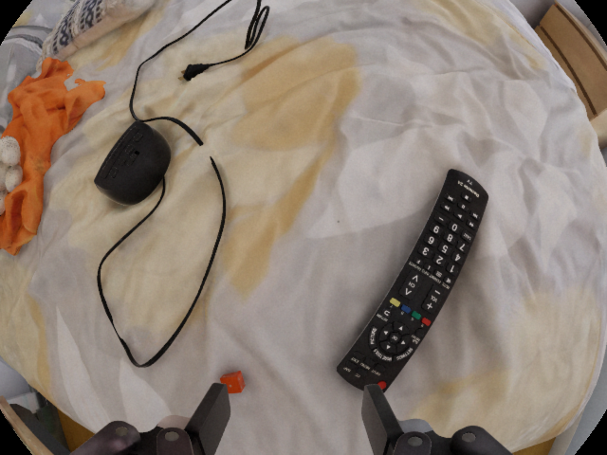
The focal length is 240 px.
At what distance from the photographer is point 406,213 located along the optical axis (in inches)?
8.57

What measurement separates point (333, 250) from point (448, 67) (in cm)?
31.2

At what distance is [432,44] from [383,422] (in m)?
0.446

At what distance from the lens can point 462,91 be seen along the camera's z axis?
0.226 meters

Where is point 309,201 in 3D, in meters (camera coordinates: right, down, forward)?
(0.005, -0.023, 0.212)

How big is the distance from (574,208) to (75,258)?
66.2cm

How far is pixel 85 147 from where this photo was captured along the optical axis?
23.5cm

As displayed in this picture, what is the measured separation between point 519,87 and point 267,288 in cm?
42.1

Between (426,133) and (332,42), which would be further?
(332,42)

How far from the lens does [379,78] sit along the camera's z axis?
23.1cm

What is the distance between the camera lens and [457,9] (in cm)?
27.1

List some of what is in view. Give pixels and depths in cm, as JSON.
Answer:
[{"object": "orange blanket", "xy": [51, 113], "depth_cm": 23.4}, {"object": "black power cord", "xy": [157, 356], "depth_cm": 15.6}, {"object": "small orange die", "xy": [233, 383], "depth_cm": 16.9}, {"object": "black remote", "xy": [444, 259], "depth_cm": 17.0}]

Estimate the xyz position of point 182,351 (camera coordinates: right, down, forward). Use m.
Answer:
(-0.115, 0.117, 0.191)

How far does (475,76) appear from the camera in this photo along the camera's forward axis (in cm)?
22.4

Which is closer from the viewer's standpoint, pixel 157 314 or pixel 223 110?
pixel 157 314

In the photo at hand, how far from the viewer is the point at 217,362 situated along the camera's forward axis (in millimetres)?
179

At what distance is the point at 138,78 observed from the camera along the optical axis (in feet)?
0.913
